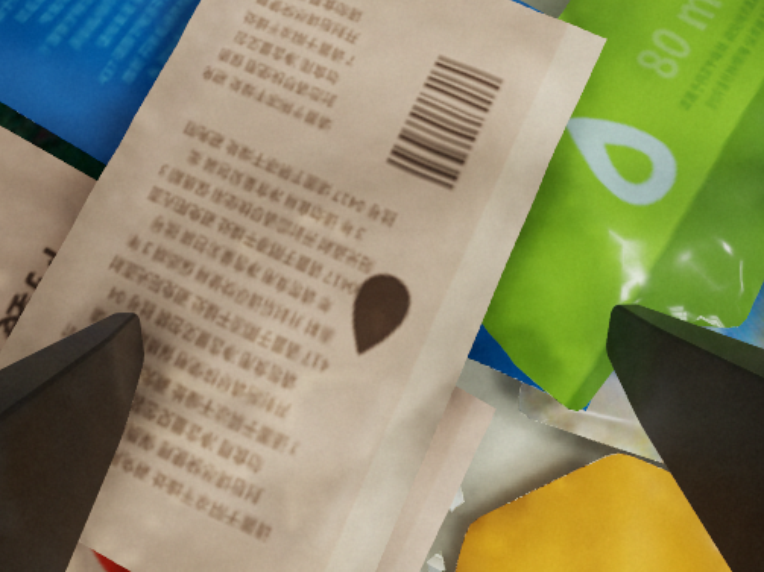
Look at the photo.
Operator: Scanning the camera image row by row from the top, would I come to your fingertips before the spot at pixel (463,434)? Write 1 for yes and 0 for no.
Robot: 1.
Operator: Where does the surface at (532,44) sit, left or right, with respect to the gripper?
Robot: Right!
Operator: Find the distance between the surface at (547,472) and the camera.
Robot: Roughly 13.1 cm.
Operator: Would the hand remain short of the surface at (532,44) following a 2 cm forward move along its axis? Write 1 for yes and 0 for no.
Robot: 1
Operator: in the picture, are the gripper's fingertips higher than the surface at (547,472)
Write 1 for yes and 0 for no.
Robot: 1.
